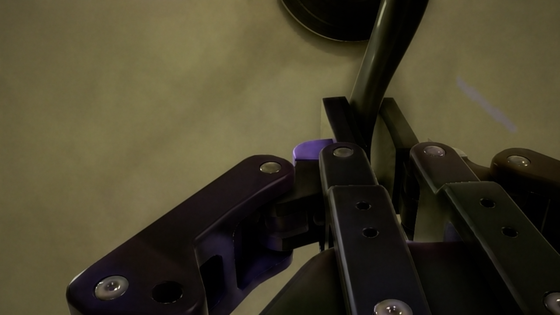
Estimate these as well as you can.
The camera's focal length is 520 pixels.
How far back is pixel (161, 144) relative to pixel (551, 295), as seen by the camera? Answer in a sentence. Pixel (161, 144) is farther by 132 mm.
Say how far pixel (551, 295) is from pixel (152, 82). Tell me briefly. Estimated: 163 mm.
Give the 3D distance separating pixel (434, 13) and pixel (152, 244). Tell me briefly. Looks like 157 mm.
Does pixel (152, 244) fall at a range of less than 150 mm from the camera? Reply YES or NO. YES
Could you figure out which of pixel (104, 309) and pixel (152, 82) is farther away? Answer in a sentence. Pixel (152, 82) is further.
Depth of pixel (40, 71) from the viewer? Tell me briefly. Depth: 199 mm.
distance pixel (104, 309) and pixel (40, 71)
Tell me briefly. Approximately 146 mm.
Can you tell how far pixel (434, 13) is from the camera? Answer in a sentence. It's about 206 mm away.
